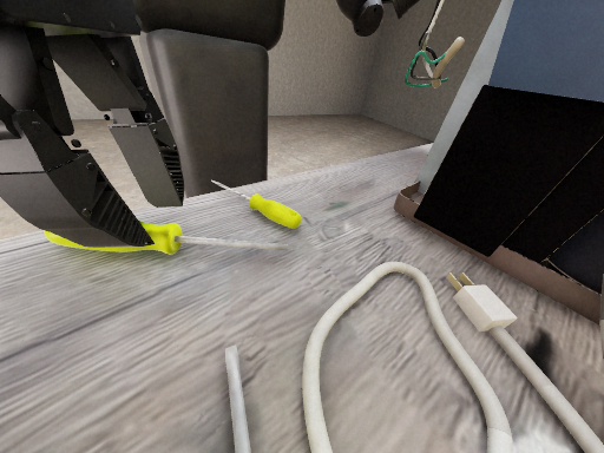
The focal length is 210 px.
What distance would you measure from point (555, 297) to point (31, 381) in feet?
1.147

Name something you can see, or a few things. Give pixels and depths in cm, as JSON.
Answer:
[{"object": "yellow-green screwdriver", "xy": [275, 214], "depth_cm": 21.0}, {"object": "white power cord", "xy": [467, 367], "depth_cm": 12.3}]

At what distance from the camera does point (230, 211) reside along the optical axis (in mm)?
229

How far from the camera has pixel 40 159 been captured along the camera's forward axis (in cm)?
8.1

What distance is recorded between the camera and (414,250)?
0.213 m

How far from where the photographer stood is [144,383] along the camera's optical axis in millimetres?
107

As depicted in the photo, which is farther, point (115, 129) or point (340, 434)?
point (115, 129)

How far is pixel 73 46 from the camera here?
4.17 inches

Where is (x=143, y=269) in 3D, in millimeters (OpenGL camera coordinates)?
(-119, -32, -160)

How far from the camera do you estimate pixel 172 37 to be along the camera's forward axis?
277 mm

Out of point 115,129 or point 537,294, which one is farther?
point 537,294

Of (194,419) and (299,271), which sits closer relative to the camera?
(194,419)

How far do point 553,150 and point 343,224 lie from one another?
0.165 m

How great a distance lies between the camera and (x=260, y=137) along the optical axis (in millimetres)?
419

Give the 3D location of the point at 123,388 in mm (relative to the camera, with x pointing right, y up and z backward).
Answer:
(-88, -80, -105)

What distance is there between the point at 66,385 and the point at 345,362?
14.1cm

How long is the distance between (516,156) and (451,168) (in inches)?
1.72

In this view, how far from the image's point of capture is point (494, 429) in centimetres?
10.2
